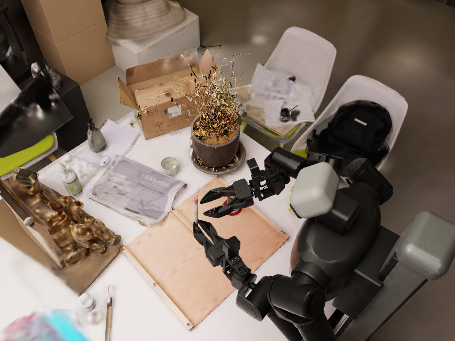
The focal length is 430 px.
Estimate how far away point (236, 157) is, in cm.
212.3
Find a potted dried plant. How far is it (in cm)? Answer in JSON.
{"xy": [220, 145], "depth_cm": 191.5}
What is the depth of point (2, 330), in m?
1.618
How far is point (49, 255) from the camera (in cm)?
177.3
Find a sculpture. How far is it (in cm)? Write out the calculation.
Pixel: (76, 241)
Edges: (28, 256), (73, 197)
Apparent size = √((73 - 28)² + (256 - 197)²) = 74 px
Physical size ≈ 31.9 cm
Distance from the camera = focal length × physical size / apparent size = 430 × 31.9 / 74 = 185.4 cm
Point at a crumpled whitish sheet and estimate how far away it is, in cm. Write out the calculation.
Pixel: (272, 82)
Edges: (251, 97), (310, 88)
Apparent size = √((310 - 251)² + (97 - 88)²) = 60 px
Physical size ≈ 38.9 cm
Distance from the camera = focal length × physical size / apparent size = 430 × 38.9 / 60 = 278.8 cm
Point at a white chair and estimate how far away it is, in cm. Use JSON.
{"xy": [315, 70], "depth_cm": 268.7}
